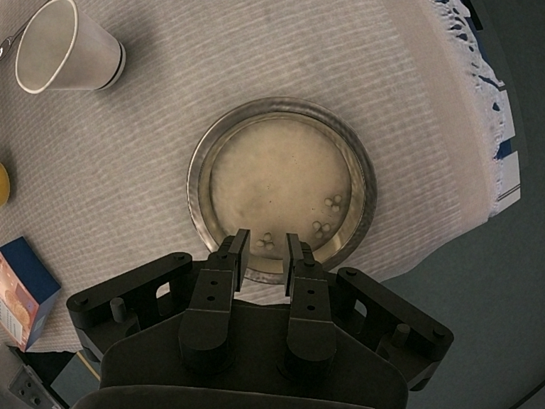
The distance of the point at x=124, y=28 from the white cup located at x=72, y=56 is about 9.5 cm.
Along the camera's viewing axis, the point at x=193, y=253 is 23.1 cm out.
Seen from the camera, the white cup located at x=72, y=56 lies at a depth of 11.6 cm.
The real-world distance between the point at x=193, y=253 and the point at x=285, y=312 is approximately 17.1 cm.
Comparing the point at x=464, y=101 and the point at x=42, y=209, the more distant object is the point at x=42, y=209.
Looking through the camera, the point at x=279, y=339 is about 6.7 cm away.
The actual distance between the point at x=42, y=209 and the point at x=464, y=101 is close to 47.8 cm.
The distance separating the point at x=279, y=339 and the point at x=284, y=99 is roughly 14.1 cm.
